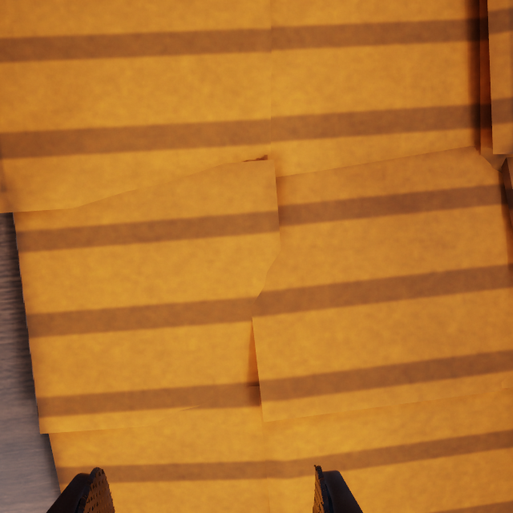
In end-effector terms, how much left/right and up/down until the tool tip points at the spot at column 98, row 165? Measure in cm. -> 3.8 to the left and 2.8 up
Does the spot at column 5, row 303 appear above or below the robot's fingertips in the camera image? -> above
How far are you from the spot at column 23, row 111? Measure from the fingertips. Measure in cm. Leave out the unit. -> 11.6
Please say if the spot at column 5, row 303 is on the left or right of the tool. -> left
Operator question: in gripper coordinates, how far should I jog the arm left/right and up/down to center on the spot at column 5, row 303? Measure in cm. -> 7.2 to the left and 1.5 down
